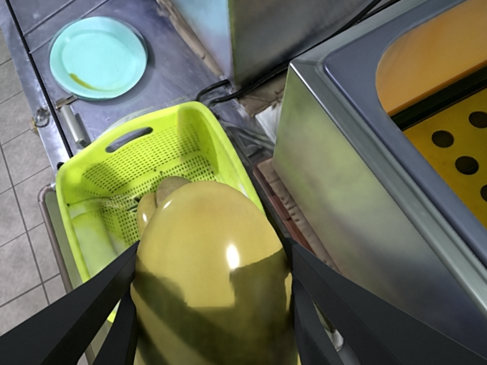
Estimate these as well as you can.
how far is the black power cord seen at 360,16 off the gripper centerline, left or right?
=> Right: 7.5 inches
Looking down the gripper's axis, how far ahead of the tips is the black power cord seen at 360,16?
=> 13.0 inches
